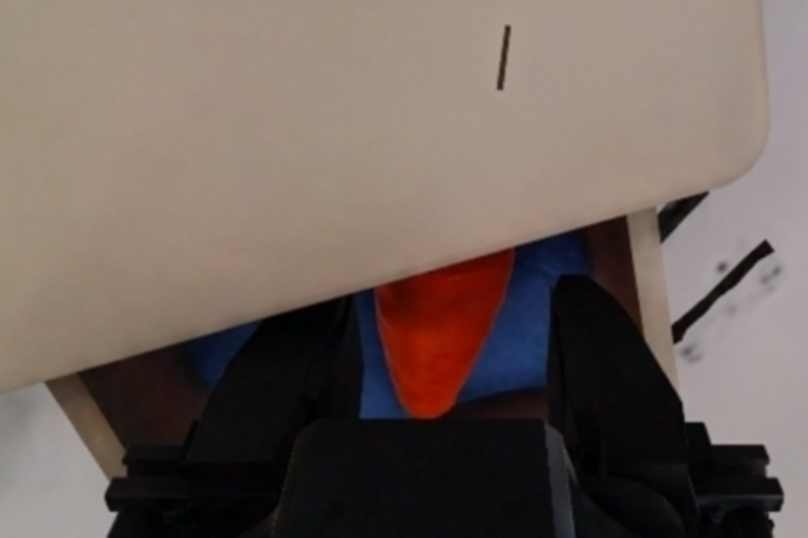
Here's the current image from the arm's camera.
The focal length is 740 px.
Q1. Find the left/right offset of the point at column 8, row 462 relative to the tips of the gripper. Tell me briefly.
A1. Looks like 5.7 in to the left.

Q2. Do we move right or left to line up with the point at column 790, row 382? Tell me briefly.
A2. Right, as far as I can tell.

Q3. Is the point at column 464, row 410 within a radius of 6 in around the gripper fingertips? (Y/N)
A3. Y.

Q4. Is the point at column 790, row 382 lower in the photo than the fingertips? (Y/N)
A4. Y.

